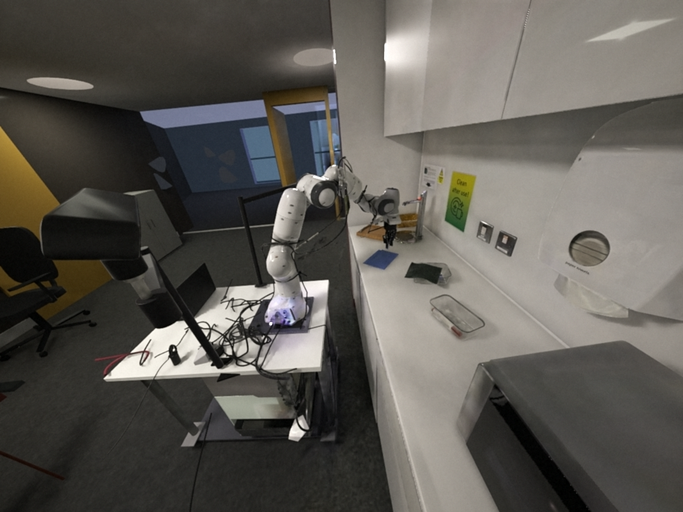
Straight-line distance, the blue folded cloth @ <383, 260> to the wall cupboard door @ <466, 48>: 86.8cm.
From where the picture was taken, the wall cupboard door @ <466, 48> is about 54.3cm away.
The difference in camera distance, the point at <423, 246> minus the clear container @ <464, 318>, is 54.5cm.
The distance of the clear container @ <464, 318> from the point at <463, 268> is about 38.3cm.
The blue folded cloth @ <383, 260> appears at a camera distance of 117.7cm.
